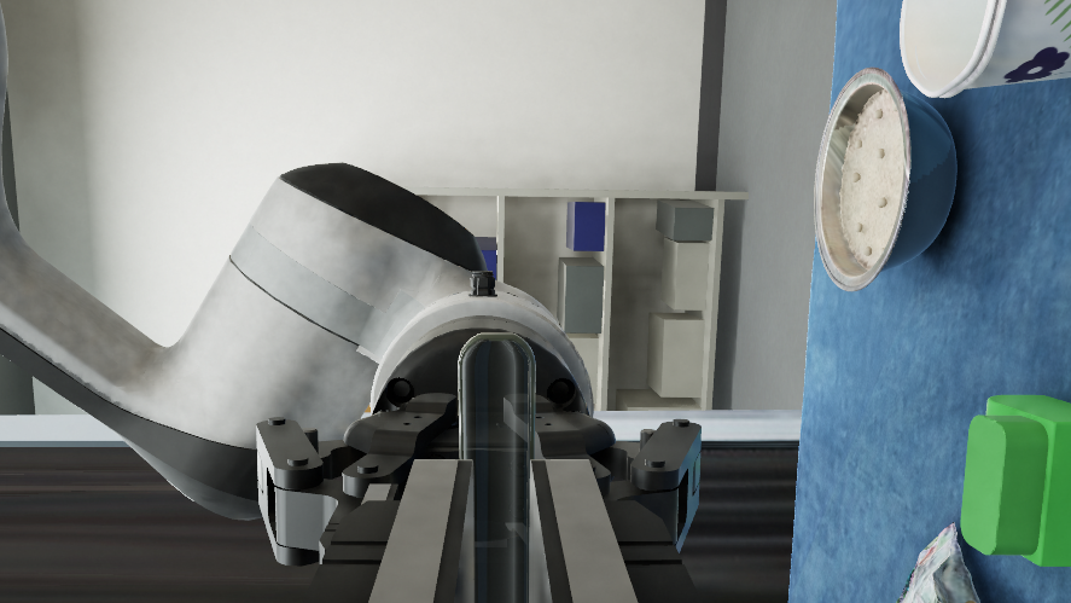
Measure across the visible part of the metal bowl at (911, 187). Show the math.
True size ≈ 11.1 cm
Edge pixels: (867, 286), (900, 89)
Size in the image = √((900 - 867)² + (286 - 89)²) = 200 px
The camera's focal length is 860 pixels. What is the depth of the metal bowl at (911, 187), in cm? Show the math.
Depth = focal length · true size / size in the image = 860 · 11.1 / 200 = 47.7 cm
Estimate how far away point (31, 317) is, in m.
0.378
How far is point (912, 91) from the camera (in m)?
0.550
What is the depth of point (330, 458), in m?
0.252
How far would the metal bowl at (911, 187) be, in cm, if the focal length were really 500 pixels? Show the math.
Depth = focal length · true size / size in the image = 500 · 11.1 / 200 = 27.8 cm
